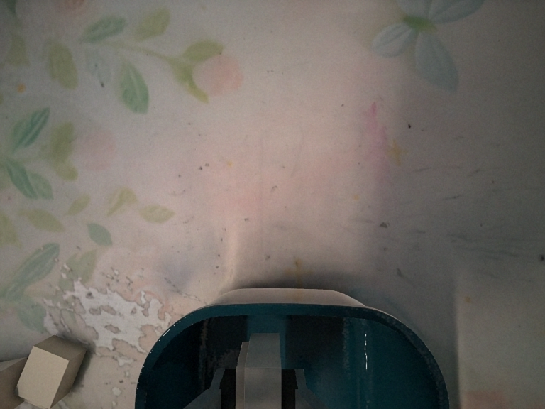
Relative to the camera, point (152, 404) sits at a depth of twelve centimetres.
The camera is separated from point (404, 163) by eighteen centimetres.
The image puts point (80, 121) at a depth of nineteen centimetres.
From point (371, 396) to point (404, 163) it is nineteen centimetres.
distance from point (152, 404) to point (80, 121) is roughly twenty-three centimetres
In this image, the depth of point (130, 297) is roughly eighteen centimetres.
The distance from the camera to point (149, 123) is nineteen centimetres.
